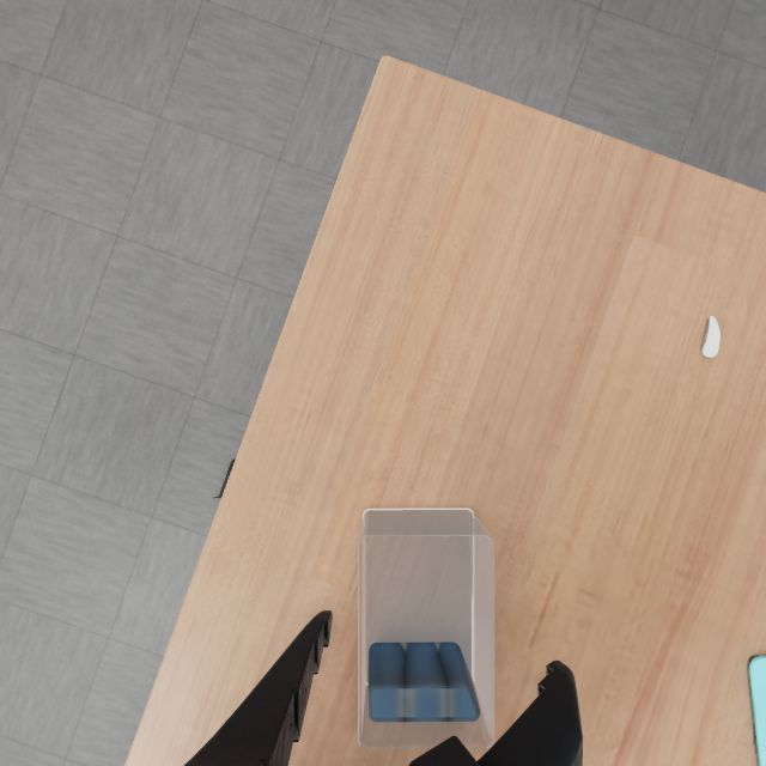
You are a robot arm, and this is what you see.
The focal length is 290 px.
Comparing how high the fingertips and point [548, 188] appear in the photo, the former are lower.
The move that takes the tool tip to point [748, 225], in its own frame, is 19.1 centimeters to the right, 18.3 centimeters up and 1.9 centimeters forward.
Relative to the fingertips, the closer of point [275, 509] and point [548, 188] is point [275, 509].
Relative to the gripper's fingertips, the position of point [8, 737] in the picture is lower.
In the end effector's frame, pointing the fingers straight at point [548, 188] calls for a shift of 9.0 centimeters to the right and 20.1 centimeters up.
